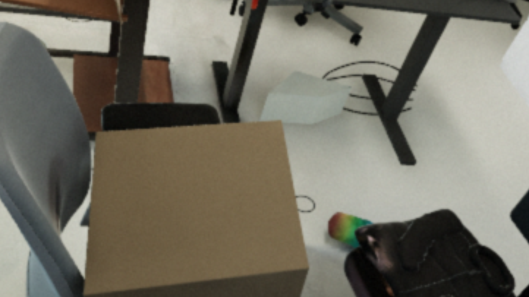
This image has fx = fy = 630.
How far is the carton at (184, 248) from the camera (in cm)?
105.6
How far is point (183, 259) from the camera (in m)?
1.03
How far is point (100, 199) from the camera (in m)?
1.09
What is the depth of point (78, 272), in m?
1.02
